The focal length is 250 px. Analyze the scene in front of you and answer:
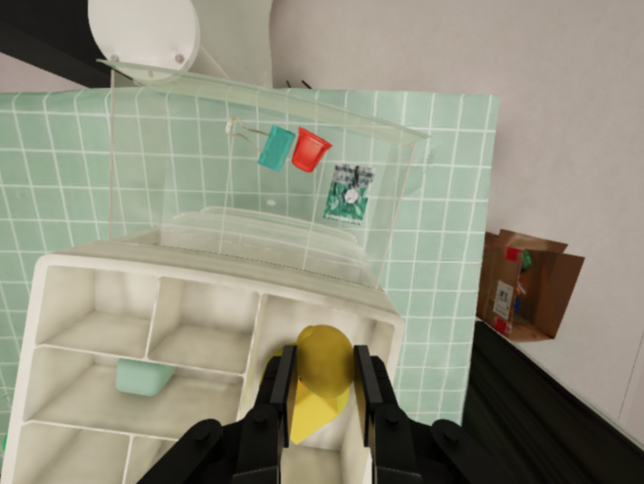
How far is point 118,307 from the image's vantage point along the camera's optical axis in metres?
0.178

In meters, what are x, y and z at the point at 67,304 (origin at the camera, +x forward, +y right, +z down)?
(0.155, -0.157, 0.037)

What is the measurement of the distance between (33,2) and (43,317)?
68.2 centimetres

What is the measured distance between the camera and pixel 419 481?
67 mm

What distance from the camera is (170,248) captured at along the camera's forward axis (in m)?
0.168

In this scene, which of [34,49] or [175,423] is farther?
[34,49]

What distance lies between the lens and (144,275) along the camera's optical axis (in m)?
0.172

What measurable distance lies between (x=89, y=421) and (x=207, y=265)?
114 mm

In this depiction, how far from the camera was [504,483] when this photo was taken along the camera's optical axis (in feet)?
0.231

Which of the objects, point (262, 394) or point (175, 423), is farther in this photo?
point (175, 423)

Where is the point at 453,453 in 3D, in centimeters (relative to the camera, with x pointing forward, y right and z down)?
(7.8, 4.1, 6.5)

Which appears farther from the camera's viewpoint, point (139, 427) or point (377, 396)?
point (139, 427)

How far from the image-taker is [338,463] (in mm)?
204

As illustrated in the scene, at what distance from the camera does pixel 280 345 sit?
188 millimetres

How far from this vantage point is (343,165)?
0.210 meters

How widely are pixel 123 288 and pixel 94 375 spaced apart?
0.066 m

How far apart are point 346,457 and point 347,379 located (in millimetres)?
123

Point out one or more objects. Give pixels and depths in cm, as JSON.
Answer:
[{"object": "teal binder clip", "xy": [269, 159], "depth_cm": 20.5}, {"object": "small red cup", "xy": [308, 150], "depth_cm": 18.8}, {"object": "green wrapped packet", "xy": [352, 198], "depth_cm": 21.3}]
